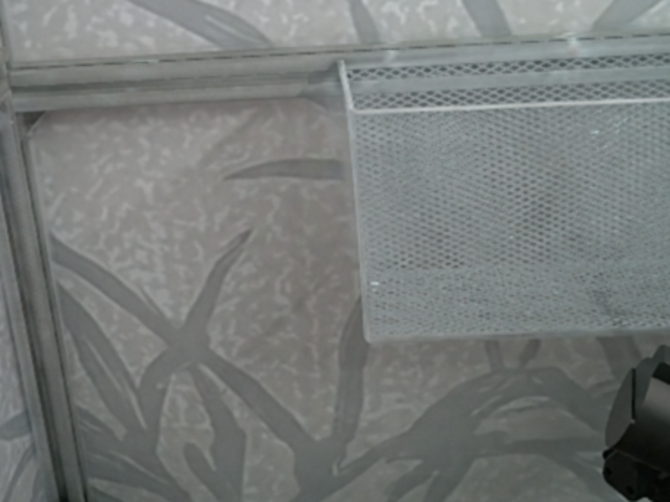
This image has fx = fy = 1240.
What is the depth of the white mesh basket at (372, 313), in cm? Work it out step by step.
Physical span ≈ 19.2 cm
Opposite edges: (597, 58), (607, 335)
Span in the image = sqrt((607 - 597)^2 + (335 - 58)^2) = 277 px
Depth = focal length * physical span / span in the image = 1240 * 19.2 / 277 = 85.9 cm
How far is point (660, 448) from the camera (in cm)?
68.7
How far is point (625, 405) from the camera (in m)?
0.711
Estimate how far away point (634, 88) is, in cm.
87.4
